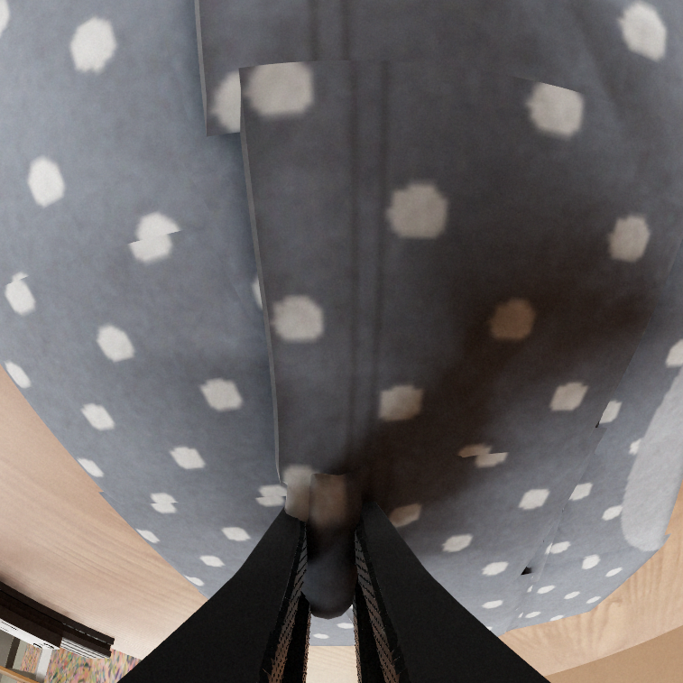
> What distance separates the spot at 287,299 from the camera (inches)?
2.5 in
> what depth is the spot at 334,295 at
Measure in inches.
2.5 in
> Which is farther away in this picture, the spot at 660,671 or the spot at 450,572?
the spot at 660,671
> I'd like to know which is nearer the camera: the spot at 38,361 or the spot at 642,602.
the spot at 38,361
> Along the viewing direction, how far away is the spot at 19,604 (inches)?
8.0 in
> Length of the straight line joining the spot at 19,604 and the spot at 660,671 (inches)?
25.1 in
